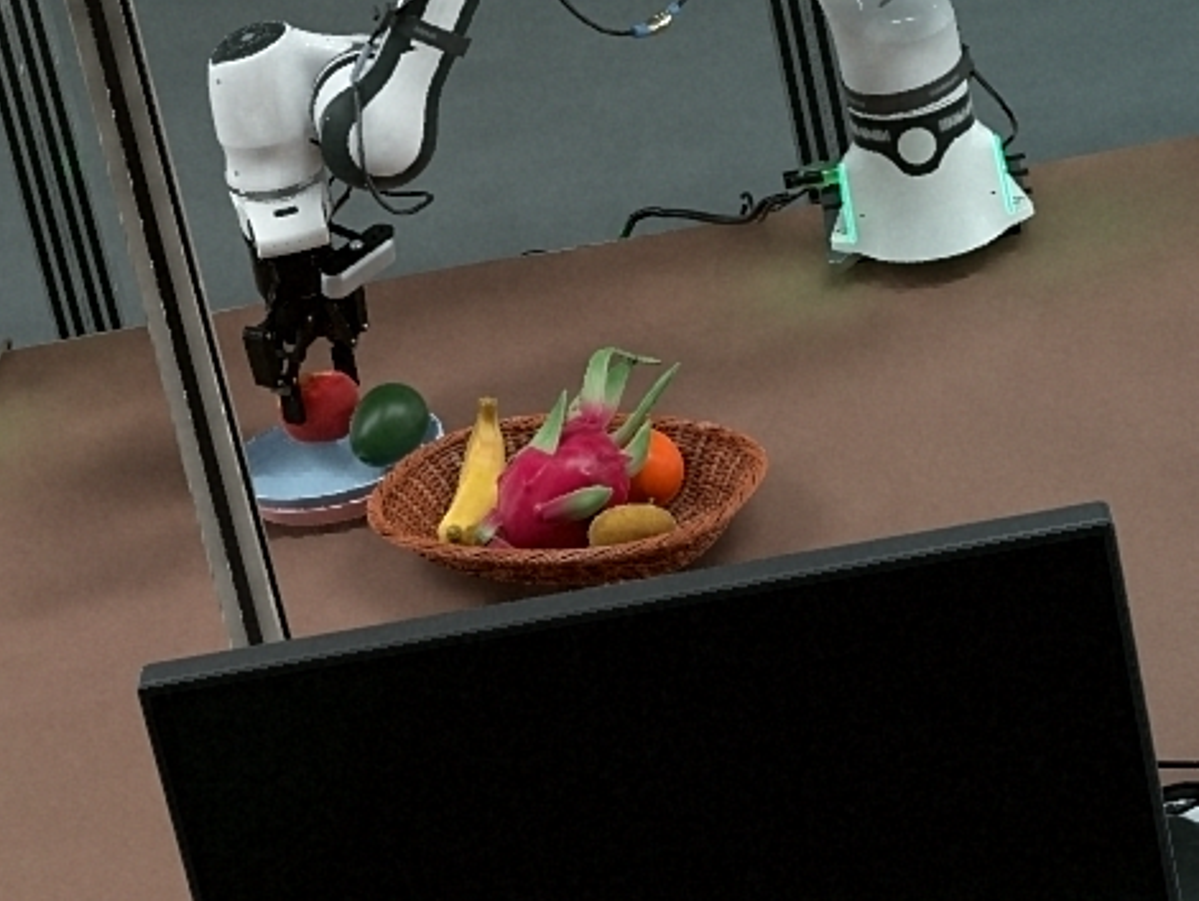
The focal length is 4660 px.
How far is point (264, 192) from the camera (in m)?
4.074
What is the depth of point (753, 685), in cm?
282.0
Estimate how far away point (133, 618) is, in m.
4.026
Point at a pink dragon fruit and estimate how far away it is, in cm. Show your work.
Location: (531, 501)
Endpoints: (538, 432), (630, 478)
Apparent size = sqrt((630 - 538)**2 + (478 - 432)**2) = 103 px
Real size ~ 8.5 cm
Depth = focal length * real size / apparent size = 4660 * 8.5 / 103 = 384.6 cm
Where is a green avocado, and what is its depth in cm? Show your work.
Location: (383, 424)
Endpoints: (350, 424), (427, 424)
Apparent size = 427 - 350 = 77 px
Real size ~ 6.9 cm
Depth = focal length * real size / apparent size = 4660 * 6.9 / 77 = 417.6 cm
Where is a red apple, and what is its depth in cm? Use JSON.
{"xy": [335, 412], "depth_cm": 417.0}
